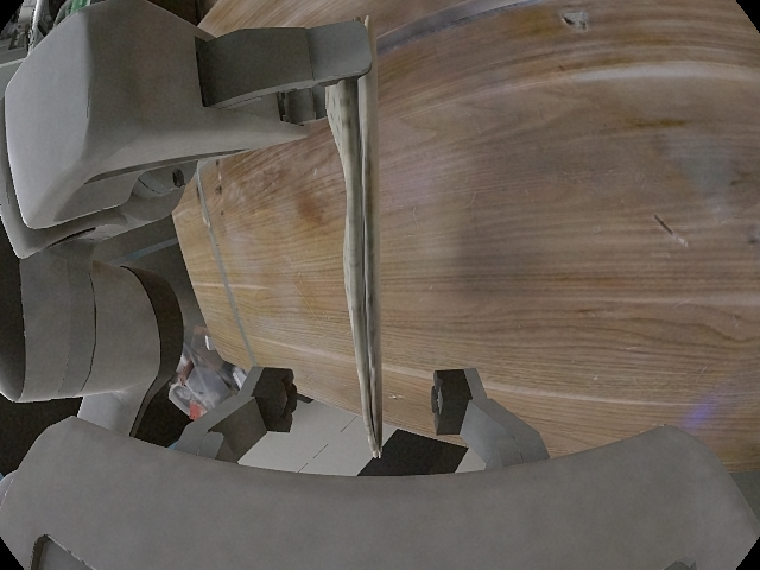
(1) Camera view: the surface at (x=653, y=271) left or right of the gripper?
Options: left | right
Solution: right
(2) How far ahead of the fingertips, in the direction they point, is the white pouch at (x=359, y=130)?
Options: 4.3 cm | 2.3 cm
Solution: 2.3 cm
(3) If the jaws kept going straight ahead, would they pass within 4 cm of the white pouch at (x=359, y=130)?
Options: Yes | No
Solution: No
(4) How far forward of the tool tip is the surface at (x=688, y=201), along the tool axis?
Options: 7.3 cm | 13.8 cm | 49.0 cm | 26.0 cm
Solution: 7.3 cm
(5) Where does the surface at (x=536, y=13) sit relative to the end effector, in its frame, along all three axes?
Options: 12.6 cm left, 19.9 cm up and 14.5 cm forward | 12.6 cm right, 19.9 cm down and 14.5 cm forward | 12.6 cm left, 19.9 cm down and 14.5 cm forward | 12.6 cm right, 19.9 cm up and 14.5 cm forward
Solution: 12.6 cm right, 19.9 cm up and 14.5 cm forward
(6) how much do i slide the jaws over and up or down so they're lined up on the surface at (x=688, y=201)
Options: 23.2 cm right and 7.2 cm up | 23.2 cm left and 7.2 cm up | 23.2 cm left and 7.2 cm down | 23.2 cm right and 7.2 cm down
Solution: 23.2 cm right and 7.2 cm up
